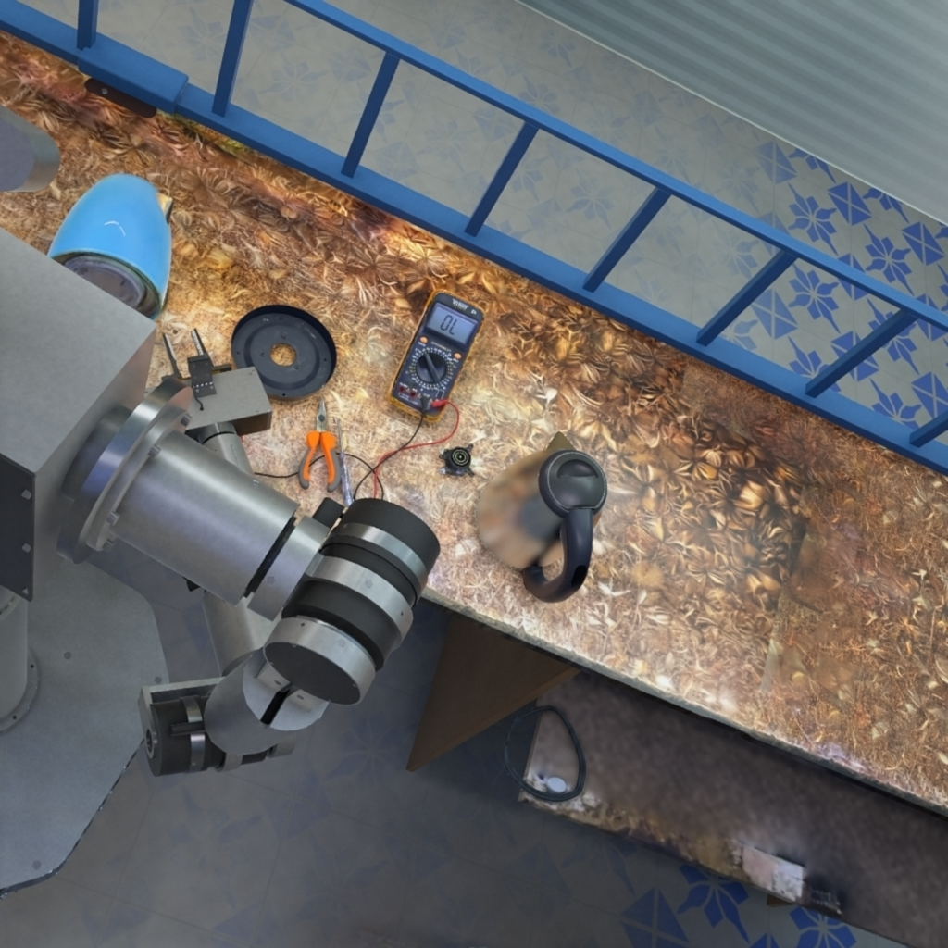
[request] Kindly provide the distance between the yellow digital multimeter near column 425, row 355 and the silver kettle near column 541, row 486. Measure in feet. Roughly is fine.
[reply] roughly 1 ft
